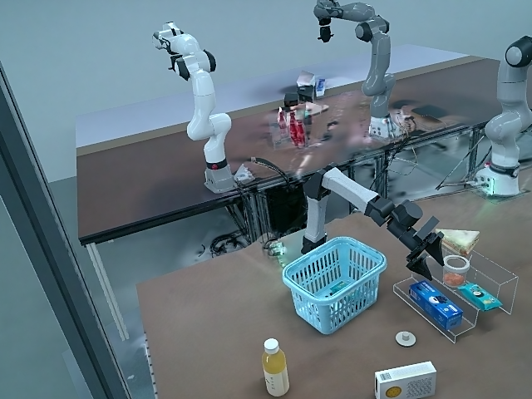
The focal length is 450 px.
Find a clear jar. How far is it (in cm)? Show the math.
Position in the image: (454, 263)
Opposite edges: (455, 255), (455, 288)
Size in the image = 288 - 255 = 33 px
Actual size ≈ 10.7 cm
Depth = focal length * actual size / size in the image = 450 * 10.7 / 33 = 145.9 cm
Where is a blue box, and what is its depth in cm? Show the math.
Position in the image: (447, 321)
Opposite edges: (414, 283), (458, 325)
Size in the image = sqrt((458 - 414)^2 + (325 - 283)^2) = 61 px
Actual size ≈ 18.7 cm
Depth = focal length * actual size / size in the image = 450 * 18.7 / 61 = 138.0 cm
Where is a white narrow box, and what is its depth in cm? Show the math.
Position in the image: (411, 377)
Opposite edges: (375, 389), (436, 377)
Size in the image = sqrt((436 - 375)^2 + (389 - 377)^2) = 62 px
Actual size ≈ 16.3 cm
Depth = focal length * actual size / size in the image = 450 * 16.3 / 62 = 118.3 cm
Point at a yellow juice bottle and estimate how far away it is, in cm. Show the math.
Position in the image: (278, 361)
Opposite edges: (264, 374), (286, 371)
Size in the image = sqrt((286 - 264)^2 + (374 - 371)^2) = 22 px
Actual size ≈ 6.4 cm
Depth = focal length * actual size / size in the image = 450 * 6.4 / 22 = 130.9 cm
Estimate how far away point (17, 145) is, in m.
0.374
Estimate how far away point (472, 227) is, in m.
1.900
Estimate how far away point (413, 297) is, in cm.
150.9
